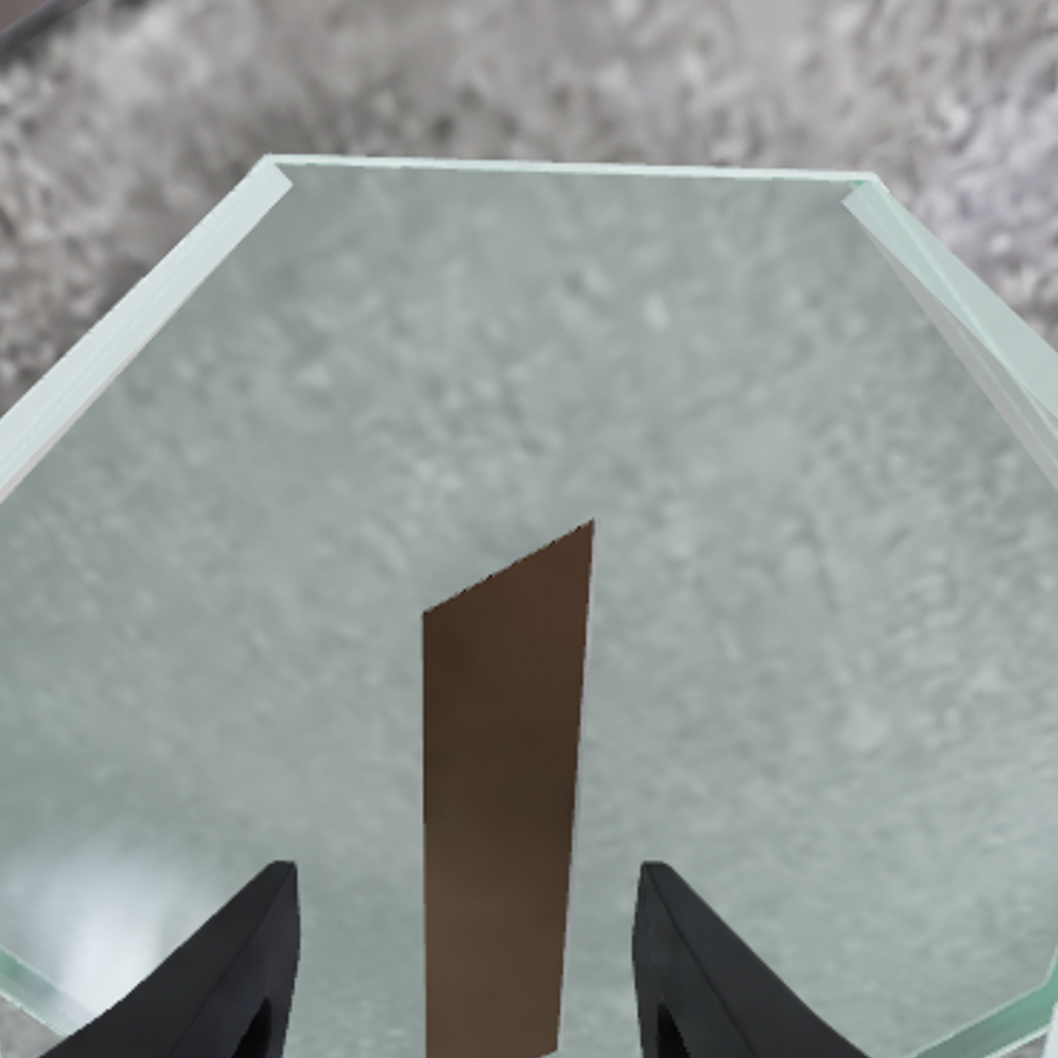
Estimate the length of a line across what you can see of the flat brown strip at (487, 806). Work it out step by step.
Actual span ≈ 1.8 cm
Edges: (423, 802), (580, 814)
Span in the image = √((580 − 423)² + (814 − 802)²) = 157 px
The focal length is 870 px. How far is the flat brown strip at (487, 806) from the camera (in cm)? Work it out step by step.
Depth = focal length × actual span / span in the image = 870 × 1.8 / 157 = 10.0 cm
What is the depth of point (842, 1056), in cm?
6.4
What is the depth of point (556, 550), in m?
0.088
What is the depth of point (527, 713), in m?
0.096
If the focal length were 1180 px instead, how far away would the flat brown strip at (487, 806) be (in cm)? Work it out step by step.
Depth = focal length × actual span / span in the image = 1180 × 1.8 / 157 = 13.5 cm
